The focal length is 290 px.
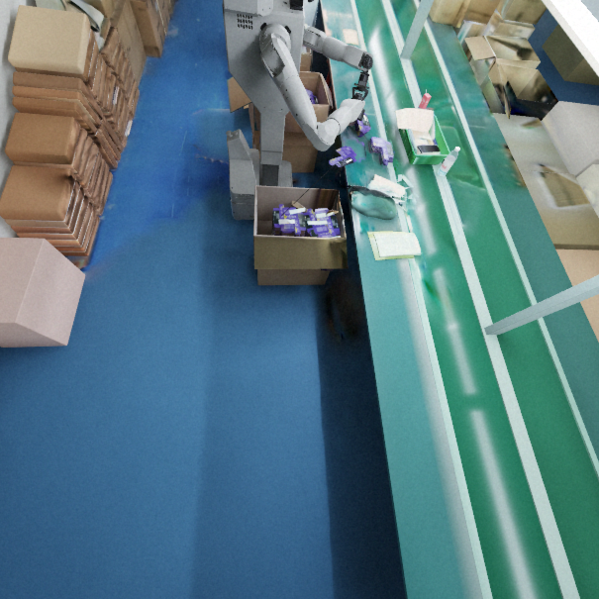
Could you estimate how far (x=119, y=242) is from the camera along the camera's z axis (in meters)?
2.338

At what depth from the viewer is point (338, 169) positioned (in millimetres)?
2952

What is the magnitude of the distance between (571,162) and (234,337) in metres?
3.101

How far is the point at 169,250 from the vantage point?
2.358 m

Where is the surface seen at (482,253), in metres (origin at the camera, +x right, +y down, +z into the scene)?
(1.118, -0.277, 1.768)

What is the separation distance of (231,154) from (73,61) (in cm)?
115.0

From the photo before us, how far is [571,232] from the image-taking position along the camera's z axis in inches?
81.60

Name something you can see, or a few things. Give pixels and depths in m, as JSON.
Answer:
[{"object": "carton", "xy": [291, 249], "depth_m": 1.741}, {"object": "green plastic bin", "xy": [433, 135], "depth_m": 2.095}]

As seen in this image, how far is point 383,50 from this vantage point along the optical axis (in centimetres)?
256.7

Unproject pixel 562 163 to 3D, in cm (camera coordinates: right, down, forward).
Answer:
(222.0, -114.3, 242.1)

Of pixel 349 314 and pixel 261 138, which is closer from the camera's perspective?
pixel 261 138

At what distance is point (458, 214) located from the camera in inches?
73.95

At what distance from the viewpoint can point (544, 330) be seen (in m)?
1.588

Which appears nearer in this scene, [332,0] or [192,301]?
[192,301]

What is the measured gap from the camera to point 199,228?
2.477 m

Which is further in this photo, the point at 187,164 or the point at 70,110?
the point at 187,164

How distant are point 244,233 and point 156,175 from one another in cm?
96.0

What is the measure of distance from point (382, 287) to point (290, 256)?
55.7 centimetres
